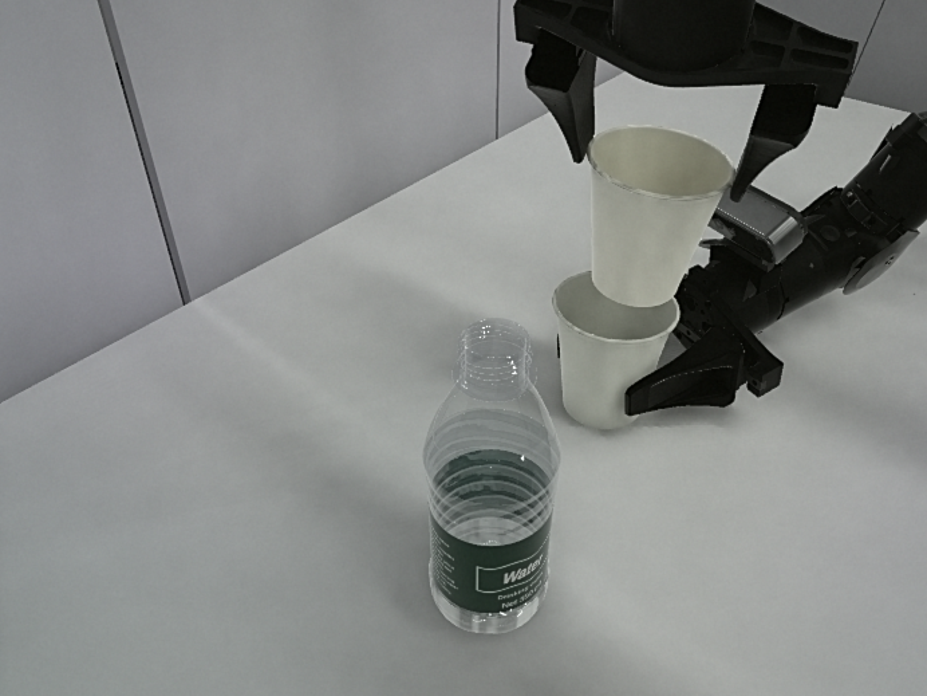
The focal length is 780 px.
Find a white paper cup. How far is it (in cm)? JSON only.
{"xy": [657, 204], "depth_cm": 38.6}
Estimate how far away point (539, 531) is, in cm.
35.2
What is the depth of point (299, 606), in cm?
40.1
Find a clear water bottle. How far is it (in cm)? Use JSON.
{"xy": [501, 554], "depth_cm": 34.7}
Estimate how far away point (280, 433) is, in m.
0.498
